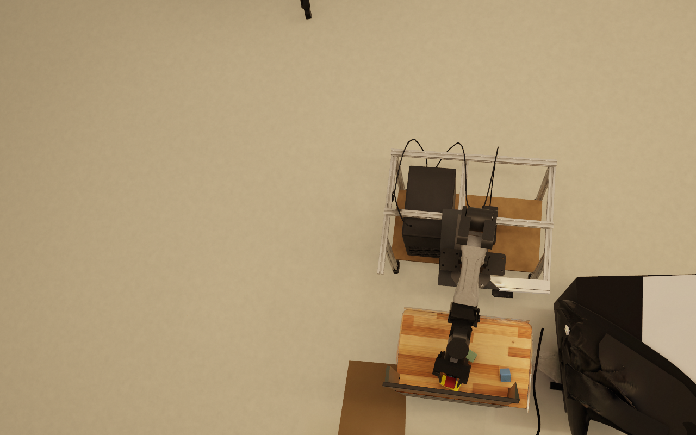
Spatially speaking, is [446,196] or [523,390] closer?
[523,390]

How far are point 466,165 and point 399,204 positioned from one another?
427 mm

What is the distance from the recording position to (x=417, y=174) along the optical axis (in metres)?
2.328

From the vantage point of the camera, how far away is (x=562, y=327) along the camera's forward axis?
2.221 meters

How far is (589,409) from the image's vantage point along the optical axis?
200.0cm

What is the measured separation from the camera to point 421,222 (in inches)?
89.67

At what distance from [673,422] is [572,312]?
0.408 meters

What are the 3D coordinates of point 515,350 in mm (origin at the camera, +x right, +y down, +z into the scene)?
(504, 401, 2055)

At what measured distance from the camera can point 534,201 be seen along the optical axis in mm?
2549

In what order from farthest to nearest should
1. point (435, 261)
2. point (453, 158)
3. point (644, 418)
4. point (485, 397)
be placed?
point (435, 261)
point (453, 158)
point (644, 418)
point (485, 397)

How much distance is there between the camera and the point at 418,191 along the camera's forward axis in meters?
2.310

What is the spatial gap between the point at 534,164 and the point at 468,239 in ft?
1.955

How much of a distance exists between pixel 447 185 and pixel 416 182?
4.21 inches

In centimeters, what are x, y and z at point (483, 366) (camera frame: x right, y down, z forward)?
(40.9, 45.0, 205.5)

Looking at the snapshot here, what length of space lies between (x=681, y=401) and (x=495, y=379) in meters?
0.526

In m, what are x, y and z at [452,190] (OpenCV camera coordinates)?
(0.352, -0.092, 2.294)

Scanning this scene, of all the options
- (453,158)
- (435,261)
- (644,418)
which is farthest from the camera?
(435,261)

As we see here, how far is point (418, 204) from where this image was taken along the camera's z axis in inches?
90.44

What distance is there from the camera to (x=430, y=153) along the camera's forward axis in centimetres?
227.2

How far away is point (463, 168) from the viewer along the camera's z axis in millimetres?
2261

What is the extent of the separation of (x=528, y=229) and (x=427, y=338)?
2.233 ft

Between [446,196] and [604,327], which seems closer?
[604,327]
